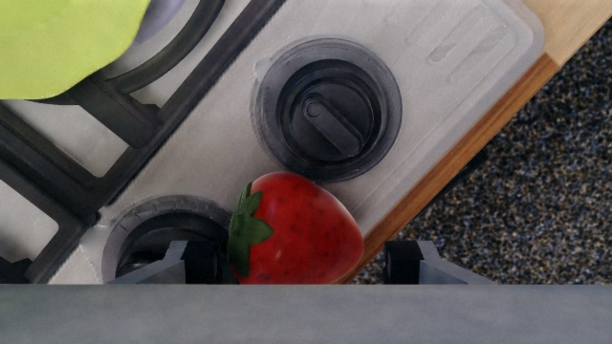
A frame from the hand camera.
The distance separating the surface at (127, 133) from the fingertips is 68 millimeters.
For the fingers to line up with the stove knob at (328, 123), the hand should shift 8 millimeters right.
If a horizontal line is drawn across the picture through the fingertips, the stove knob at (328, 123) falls above it.
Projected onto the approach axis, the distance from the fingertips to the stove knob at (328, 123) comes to 6 millimeters.
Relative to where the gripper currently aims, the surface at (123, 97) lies 56 millimeters left and 49 millimeters up.
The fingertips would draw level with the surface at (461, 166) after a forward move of 40 millimeters.
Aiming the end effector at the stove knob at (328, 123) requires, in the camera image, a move up.
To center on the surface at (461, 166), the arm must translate right.
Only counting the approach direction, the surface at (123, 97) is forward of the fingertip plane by 14 millimeters.
